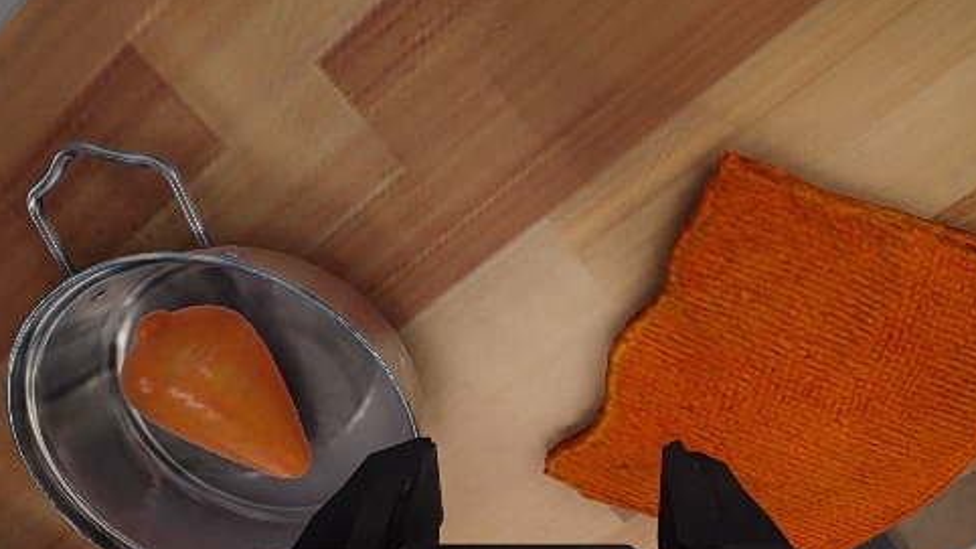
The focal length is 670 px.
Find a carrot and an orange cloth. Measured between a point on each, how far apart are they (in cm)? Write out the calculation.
Carrot: at (225, 414), depth ≈ 16.0 cm
Orange cloth: at (843, 430), depth ≈ 17.8 cm
Offset in the image plane ≈ 15.4 cm
Depth offset = 17.8 − 16.0 = 1.8 cm
Straight-line distance = √(offset in the image plane² + depth offset²) = √(15.4² + 1.8²) = 15.5 cm
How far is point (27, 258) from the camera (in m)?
0.17
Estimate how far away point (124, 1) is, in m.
0.15
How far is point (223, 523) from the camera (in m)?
0.20
